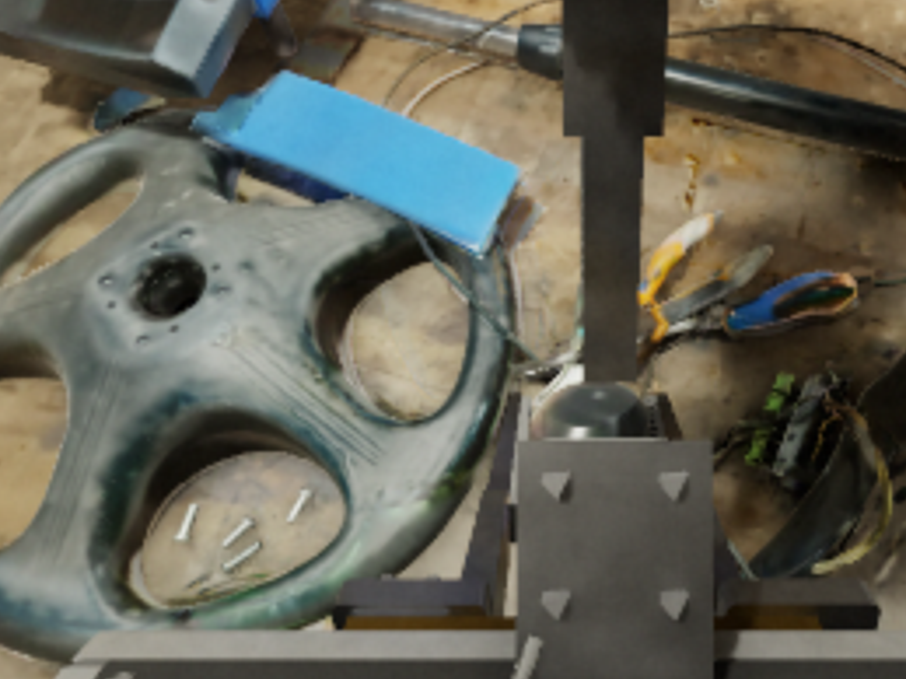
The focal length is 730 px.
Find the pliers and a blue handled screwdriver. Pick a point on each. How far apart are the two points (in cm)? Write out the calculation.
Pliers: at (746, 264), depth ≈ 52.4 cm
Blue handled screwdriver: at (816, 285), depth ≈ 49.8 cm
Gap in the image plane ≈ 4.5 cm
Depth gap = 52.4 − 49.8 = 2.6 cm
Total distance = √(gap in the image plane² + depth gap²) = √(4.5² + 2.6²) = 5.2 cm
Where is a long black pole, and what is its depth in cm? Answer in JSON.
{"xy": [816, 113], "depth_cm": 57.3}
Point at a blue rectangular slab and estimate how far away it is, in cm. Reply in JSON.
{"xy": [337, 131], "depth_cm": 53.7}
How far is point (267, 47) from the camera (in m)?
0.66
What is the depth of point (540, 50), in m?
0.60
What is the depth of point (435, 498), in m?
0.44
